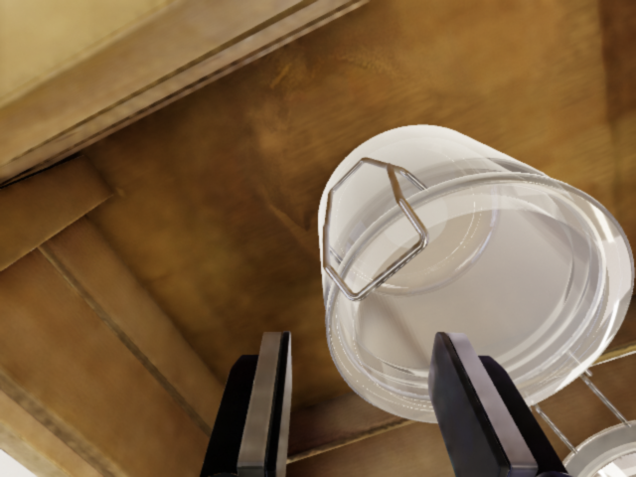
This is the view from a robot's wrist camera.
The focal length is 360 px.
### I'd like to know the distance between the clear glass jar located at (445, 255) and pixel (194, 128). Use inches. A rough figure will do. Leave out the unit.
6

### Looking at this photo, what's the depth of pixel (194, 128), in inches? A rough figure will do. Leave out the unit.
7

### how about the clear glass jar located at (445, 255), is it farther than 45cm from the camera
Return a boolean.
False

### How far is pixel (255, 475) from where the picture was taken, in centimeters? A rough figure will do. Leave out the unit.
6

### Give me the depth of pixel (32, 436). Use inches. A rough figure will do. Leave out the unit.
5

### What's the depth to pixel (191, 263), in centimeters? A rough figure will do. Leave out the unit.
20

